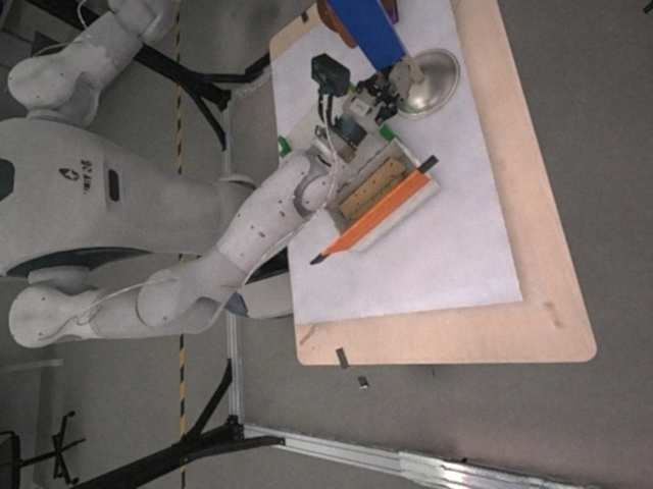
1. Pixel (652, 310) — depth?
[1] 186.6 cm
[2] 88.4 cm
2
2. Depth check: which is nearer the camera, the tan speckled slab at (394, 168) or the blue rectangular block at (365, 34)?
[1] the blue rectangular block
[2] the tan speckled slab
1
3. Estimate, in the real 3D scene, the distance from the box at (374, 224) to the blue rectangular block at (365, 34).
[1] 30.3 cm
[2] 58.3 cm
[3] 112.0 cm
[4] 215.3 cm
1
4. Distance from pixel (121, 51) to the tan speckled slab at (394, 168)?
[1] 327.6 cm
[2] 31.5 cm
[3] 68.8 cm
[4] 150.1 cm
3
